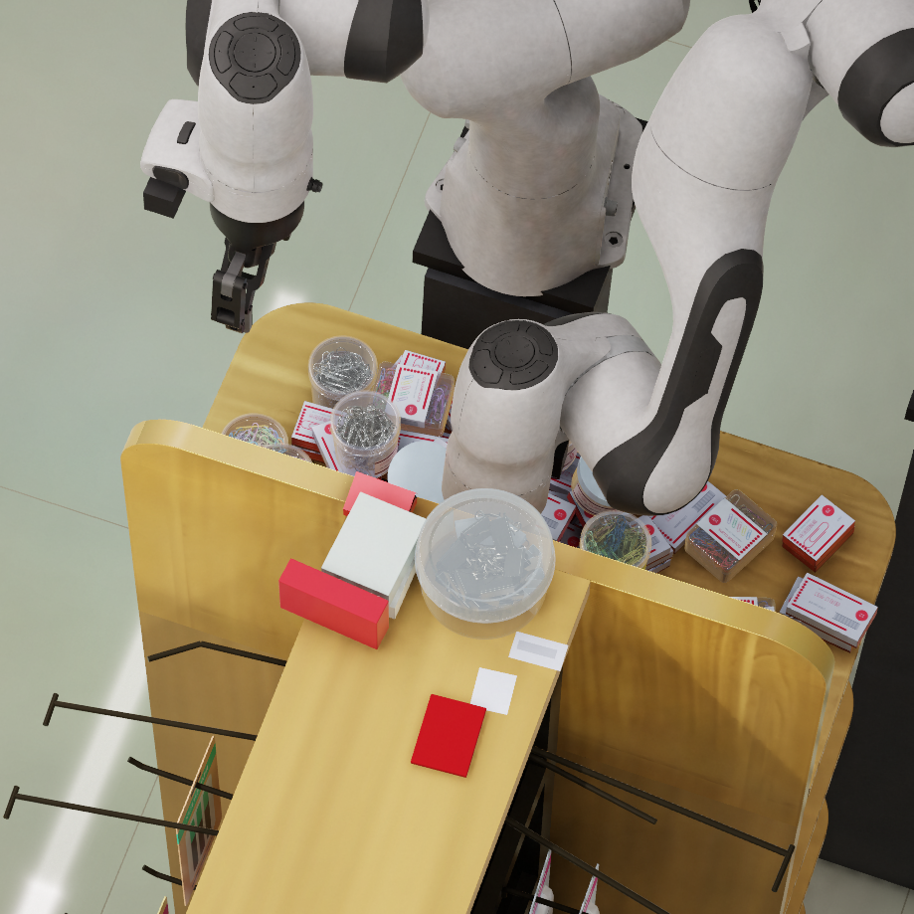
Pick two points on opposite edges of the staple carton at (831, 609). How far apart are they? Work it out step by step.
Real size ~ 7.0 cm
Edges: (794, 591), (868, 628)
Size in pixels = sqrt((868 - 794)**2 + (628 - 591)**2) = 83 px
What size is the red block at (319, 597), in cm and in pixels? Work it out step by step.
Real size ~ 9.6 cm
Edges: (278, 579), (388, 627)
Size in pixels = sqrt((388 - 278)**2 + (627 - 579)**2) = 120 px
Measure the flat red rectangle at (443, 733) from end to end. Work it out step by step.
Real size ~ 4.5 cm
Edges: (420, 727), (476, 743)
Size in pixels = sqrt((476 - 420)**2 + (743 - 727)**2) = 58 px
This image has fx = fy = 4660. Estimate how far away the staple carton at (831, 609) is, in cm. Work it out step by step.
Depth = focal length * real size / size in pixels = 4660 * 7.0 / 83 = 393.0 cm
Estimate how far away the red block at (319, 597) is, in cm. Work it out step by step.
Depth = focal length * real size / size in pixels = 4660 * 9.6 / 120 = 372.8 cm
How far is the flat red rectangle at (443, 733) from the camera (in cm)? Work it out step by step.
Depth = focal length * real size / size in pixels = 4660 * 4.5 / 58 = 361.6 cm
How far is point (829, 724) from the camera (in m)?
3.962
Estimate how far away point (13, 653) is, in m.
5.051
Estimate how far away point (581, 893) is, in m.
4.262
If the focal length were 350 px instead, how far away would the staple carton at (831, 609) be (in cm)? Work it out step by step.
Depth = focal length * real size / size in pixels = 350 * 7.0 / 83 = 29.5 cm
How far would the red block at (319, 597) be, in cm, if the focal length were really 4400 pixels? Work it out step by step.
Depth = focal length * real size / size in pixels = 4400 * 9.6 / 120 = 352.0 cm
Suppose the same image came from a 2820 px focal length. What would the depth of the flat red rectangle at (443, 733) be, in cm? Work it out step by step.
Depth = focal length * real size / size in pixels = 2820 * 4.5 / 58 = 218.8 cm
